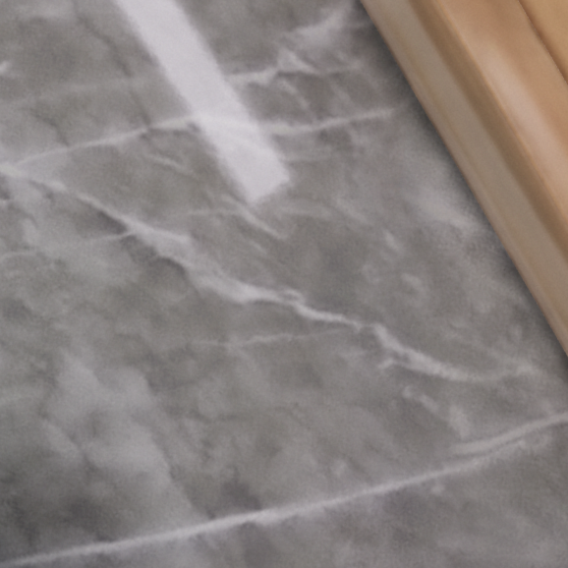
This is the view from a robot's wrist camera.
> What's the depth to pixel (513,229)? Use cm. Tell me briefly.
Maybe 21.6 cm.
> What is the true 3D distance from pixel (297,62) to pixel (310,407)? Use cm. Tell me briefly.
9.3 cm or so.
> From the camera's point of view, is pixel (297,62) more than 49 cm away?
no
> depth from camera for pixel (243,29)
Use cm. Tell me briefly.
It's 23.7 cm away.
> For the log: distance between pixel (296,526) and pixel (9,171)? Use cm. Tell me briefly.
12.1 cm or so.
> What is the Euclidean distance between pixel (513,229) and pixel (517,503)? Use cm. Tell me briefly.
approx 7.4 cm
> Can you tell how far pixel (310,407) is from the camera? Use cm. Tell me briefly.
It's roughly 23.2 cm from the lens.
